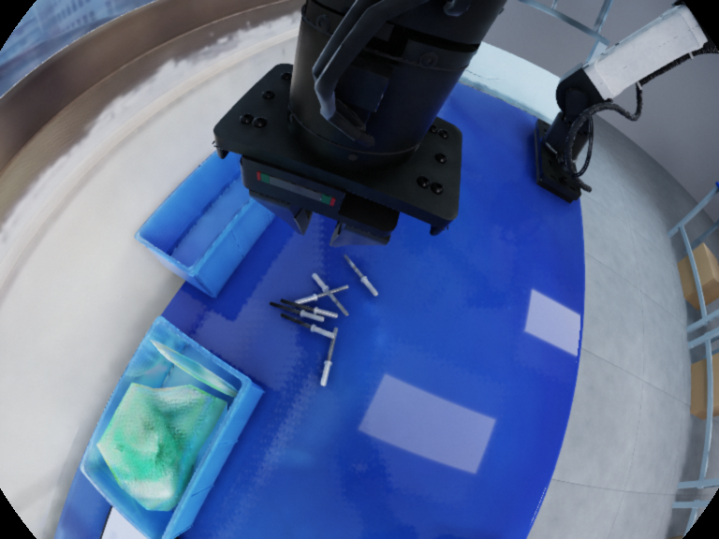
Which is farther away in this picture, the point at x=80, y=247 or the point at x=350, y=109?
point at x=80, y=247
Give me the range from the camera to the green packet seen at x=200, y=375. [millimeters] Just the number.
149
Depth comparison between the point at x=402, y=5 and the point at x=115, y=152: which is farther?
point at x=115, y=152
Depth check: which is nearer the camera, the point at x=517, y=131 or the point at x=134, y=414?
point at x=134, y=414
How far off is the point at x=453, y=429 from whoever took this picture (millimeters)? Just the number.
195
